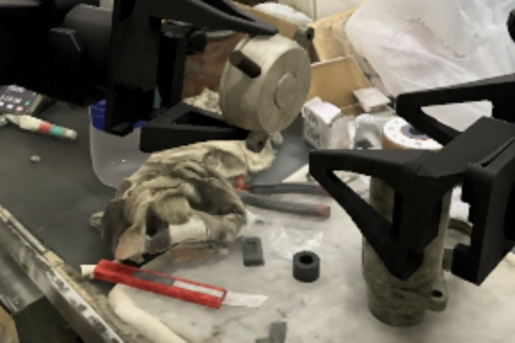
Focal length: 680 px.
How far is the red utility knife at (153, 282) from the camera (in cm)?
66.9
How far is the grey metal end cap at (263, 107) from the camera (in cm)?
43.4
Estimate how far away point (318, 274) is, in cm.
63.7
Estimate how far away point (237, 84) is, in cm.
42.2
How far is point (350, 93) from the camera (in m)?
0.857
